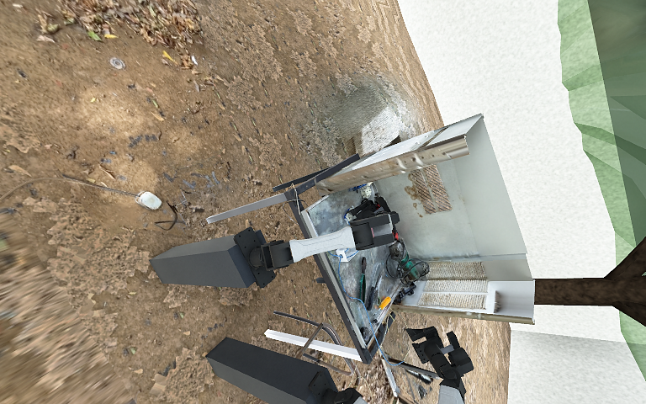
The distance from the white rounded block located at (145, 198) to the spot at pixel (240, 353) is 3.1 ft.
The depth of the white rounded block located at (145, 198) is 4.5 ft.
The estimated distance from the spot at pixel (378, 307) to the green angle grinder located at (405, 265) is 1.0 ft.
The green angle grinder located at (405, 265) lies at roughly 5.0 ft from the camera.
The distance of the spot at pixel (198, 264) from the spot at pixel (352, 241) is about 2.0 ft.
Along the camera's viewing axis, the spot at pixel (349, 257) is 4.0 ft out.
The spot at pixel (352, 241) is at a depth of 2.7 ft.
